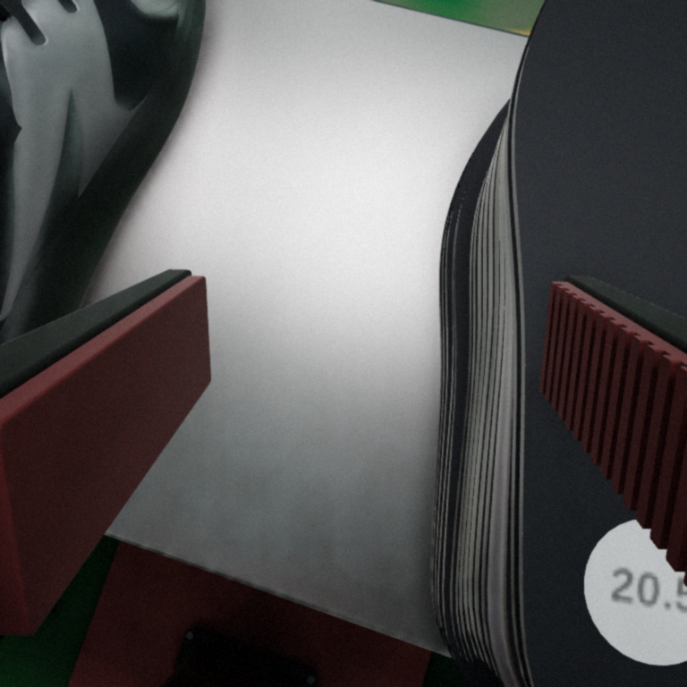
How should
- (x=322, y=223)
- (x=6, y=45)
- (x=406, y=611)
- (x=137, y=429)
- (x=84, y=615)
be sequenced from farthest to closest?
1. (x=84, y=615)
2. (x=322, y=223)
3. (x=406, y=611)
4. (x=6, y=45)
5. (x=137, y=429)

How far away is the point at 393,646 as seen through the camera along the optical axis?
0.864m

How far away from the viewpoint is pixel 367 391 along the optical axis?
23.4 cm

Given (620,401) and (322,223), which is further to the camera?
(322,223)

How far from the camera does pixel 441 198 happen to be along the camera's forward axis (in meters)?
0.245

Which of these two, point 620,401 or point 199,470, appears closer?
point 620,401

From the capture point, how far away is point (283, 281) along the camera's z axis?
0.243 metres

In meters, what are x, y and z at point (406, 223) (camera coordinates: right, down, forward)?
(0.025, -0.047, 0.245)

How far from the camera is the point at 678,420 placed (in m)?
0.067

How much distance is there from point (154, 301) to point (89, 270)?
156 millimetres

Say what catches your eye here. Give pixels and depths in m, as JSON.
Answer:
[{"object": "dark grey insole", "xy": [516, 292], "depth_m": 0.151}]

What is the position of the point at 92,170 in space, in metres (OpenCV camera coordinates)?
(-0.088, -0.061, 0.220)

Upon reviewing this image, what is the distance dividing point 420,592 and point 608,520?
10.1 centimetres

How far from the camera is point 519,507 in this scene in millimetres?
142

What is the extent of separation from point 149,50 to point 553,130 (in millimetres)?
150

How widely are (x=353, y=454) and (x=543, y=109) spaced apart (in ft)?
0.433

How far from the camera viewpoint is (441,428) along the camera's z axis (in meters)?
0.221

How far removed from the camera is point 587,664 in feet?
0.430
